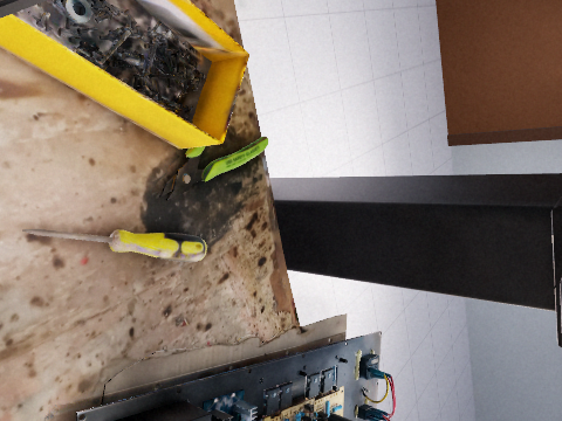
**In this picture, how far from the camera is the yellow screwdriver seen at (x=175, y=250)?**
Its depth is about 0.399 m.

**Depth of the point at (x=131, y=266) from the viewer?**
About 0.395 m from the camera.

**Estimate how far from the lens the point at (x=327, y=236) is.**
That's 0.834 m.

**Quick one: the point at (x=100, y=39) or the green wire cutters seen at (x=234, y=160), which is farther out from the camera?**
It's the green wire cutters seen at (x=234, y=160).

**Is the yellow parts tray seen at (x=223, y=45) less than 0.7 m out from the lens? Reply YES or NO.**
YES

